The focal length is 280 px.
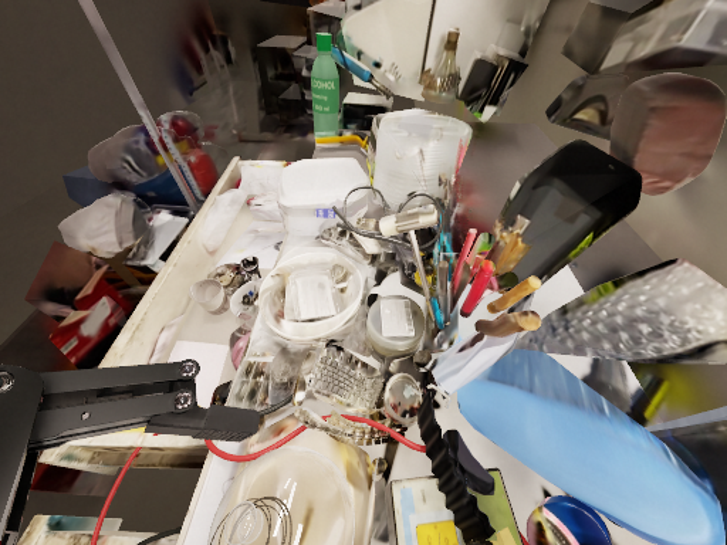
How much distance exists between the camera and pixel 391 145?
0.35 m

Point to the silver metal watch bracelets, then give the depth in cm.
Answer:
[340, 381], 24.2 cm

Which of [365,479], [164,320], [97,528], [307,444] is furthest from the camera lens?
[164,320]

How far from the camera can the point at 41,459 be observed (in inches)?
11.91

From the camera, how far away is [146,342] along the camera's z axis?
0.43 meters

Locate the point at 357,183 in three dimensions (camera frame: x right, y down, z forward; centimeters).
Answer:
(-1.0, -13.3, 41.7)

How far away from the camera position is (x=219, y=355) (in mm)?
481

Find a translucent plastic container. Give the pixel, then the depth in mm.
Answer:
(402, 142), 356 mm

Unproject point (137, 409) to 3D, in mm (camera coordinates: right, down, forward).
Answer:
(-69, 42, 85)

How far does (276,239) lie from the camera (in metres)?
0.67

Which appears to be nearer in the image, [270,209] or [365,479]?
[365,479]

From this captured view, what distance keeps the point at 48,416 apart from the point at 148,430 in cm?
2.6

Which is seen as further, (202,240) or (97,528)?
(202,240)

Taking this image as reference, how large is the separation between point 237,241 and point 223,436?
2.057ft

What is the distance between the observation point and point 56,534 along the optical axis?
0.898 ft

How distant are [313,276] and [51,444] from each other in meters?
0.26

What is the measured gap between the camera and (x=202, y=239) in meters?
0.58

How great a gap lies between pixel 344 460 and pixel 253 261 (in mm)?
457

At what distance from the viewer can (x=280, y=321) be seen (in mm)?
291
